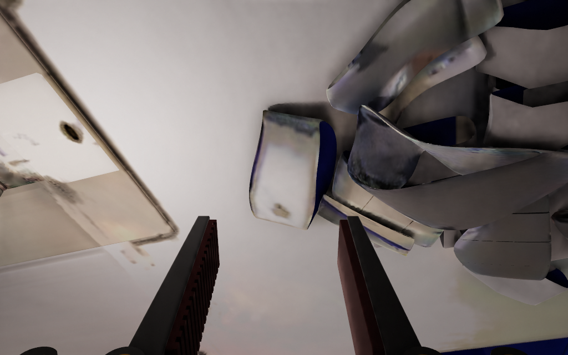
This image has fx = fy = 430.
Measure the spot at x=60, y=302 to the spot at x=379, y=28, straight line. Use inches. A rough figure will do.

13 inches

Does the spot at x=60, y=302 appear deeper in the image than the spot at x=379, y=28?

yes

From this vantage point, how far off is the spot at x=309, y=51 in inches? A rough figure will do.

8 inches

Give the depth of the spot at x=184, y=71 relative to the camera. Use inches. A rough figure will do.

8 inches

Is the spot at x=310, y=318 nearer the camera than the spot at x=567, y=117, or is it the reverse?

the spot at x=567, y=117

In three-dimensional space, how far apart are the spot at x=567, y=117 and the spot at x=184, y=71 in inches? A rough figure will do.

7 inches

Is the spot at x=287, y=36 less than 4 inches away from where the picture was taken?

no

